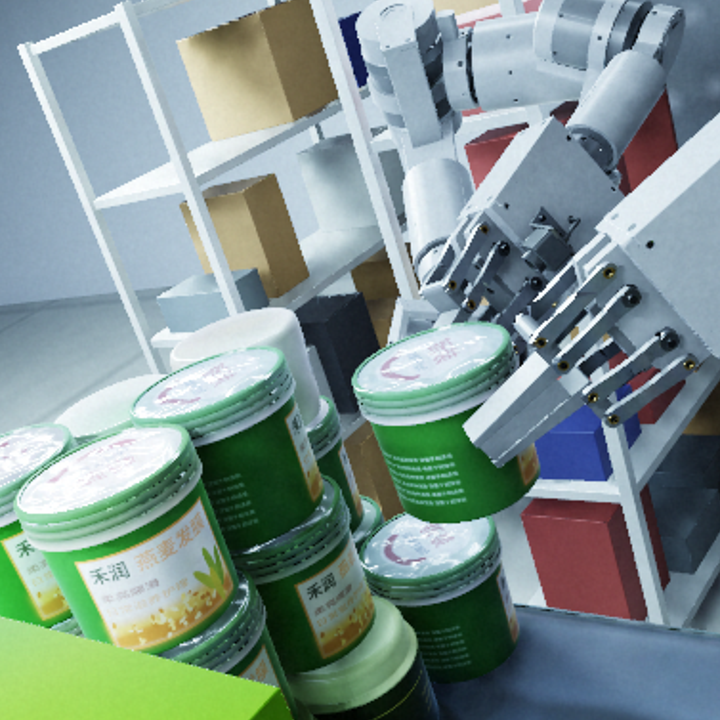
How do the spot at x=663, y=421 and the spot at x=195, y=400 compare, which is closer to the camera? The spot at x=195, y=400.
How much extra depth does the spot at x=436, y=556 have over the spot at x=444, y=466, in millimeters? 93 millimeters.
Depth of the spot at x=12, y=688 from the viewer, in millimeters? 358 millimeters.
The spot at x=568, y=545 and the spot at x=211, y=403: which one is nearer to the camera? The spot at x=211, y=403.
